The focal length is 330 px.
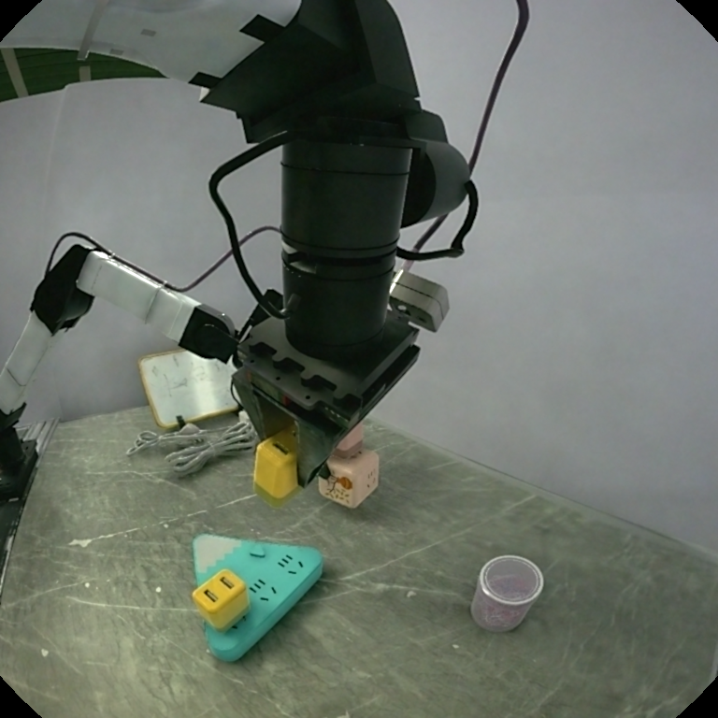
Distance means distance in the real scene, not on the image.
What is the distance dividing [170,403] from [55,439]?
320 mm

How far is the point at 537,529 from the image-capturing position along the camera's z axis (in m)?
0.342

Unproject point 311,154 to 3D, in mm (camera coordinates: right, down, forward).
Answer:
(-18, -76, 106)

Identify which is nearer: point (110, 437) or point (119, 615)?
point (119, 615)

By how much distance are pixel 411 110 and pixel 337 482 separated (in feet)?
1.211

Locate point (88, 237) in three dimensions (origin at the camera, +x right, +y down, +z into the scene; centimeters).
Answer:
(-37.7, -16.9, 32.9)

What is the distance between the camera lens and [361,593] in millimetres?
276

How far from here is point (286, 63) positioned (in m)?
0.085

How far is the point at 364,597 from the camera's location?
0.884 feet

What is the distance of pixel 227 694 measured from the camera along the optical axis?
0.150 metres

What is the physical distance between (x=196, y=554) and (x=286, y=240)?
0.302m

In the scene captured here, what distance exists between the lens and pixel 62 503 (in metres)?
0.331

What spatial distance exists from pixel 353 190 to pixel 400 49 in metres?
0.071

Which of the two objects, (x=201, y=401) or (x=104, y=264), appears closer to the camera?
(x=104, y=264)

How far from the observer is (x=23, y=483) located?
13.20 inches

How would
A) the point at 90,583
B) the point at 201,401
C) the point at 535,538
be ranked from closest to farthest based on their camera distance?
the point at 90,583 → the point at 535,538 → the point at 201,401

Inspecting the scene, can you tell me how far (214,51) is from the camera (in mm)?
72
